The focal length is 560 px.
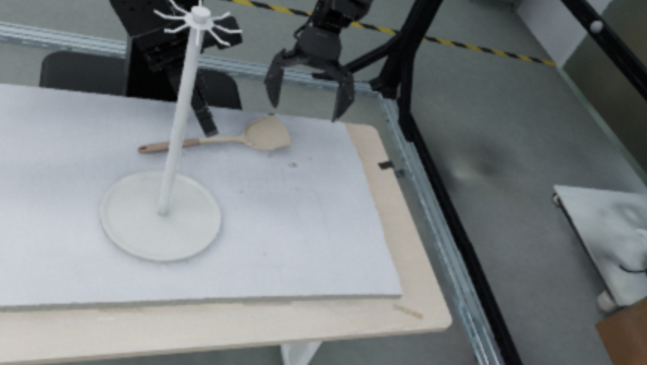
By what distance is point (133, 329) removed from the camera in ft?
2.998

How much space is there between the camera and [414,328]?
3.567 feet

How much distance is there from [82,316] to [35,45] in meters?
1.636

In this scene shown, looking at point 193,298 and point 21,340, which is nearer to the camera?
point 21,340

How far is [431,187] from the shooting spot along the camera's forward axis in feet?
7.662

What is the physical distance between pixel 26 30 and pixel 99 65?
64.6 centimetres

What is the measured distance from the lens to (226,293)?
3.233 feet

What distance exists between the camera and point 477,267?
83.05 inches

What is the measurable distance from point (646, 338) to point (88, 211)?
191.6cm

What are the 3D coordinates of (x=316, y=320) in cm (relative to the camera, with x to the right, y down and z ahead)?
(-1.2, 25.5, 102.9)

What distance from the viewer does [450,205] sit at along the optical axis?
7.541 feet

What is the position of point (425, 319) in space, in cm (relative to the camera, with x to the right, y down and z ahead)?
(20.6, 27.6, 111.0)

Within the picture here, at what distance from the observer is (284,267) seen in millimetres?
1063

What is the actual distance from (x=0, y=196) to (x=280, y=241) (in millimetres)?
481

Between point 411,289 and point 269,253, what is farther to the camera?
point 411,289

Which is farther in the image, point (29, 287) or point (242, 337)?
point (242, 337)

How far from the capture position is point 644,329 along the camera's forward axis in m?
1.965
